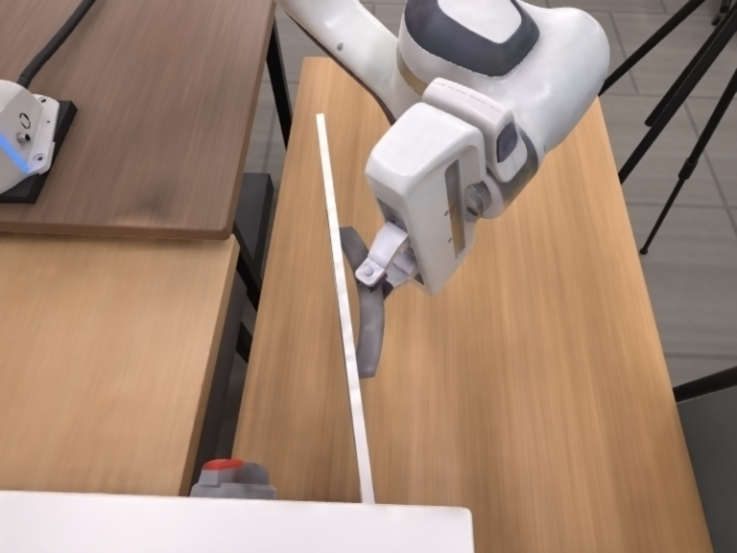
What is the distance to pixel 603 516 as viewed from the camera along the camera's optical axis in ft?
1.84

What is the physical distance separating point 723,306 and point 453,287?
4.399 feet

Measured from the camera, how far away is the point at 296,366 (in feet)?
2.11

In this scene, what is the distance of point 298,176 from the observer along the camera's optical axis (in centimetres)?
80.0

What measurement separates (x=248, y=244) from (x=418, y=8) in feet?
3.96

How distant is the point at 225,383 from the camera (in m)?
0.77

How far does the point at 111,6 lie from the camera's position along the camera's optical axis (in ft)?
2.94

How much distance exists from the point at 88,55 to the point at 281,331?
664 mm

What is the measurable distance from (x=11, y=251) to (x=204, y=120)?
383mm

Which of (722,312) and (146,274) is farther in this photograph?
(722,312)

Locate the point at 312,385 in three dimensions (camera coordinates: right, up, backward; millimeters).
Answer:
(-81, -157, -630)

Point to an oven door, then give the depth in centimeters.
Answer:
(373, 308), 33.7 centimeters

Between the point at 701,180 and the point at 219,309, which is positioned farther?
the point at 701,180

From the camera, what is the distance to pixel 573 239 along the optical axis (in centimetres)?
74.8

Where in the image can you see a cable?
(37, 62)

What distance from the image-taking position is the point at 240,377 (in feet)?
4.47

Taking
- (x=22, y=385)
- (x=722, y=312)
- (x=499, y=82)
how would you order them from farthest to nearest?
1. (x=722, y=312)
2. (x=22, y=385)
3. (x=499, y=82)

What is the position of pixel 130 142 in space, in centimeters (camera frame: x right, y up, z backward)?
(-39.9, 22.5, -73.2)

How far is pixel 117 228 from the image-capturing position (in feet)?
2.17
